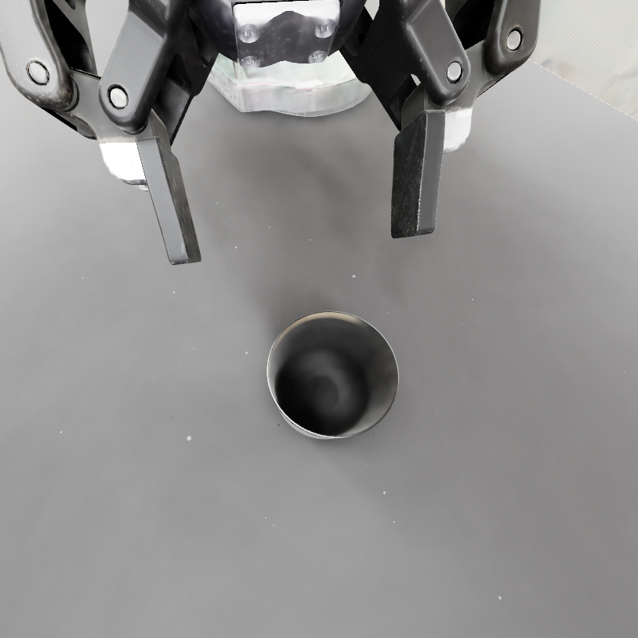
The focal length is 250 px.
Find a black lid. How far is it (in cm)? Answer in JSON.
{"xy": [353, 360], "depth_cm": 14.5}
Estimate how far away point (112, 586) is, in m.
0.122
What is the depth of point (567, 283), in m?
0.179
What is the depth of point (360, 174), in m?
0.219
